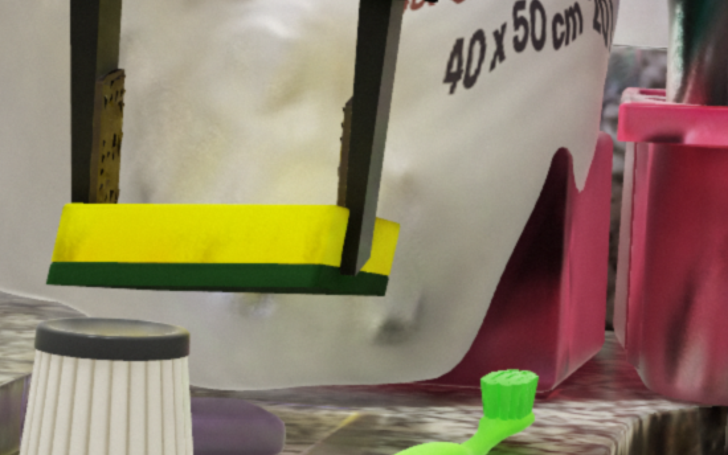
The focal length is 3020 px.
Depth estimate for the yellow sponge at x=95, y=254, please. Measure in m.
Answer: 0.789 meters.
Can you tell how far the green toothbrush at x=511, y=386 is from the camera, in m?
Answer: 0.840 meters.
What's the distance to the spot at x=135, y=396 from the camera position, in m?
Answer: 0.699 meters.
How far from the camera would you say the spot at x=140, y=330 is, in m?
Answer: 0.721 meters.
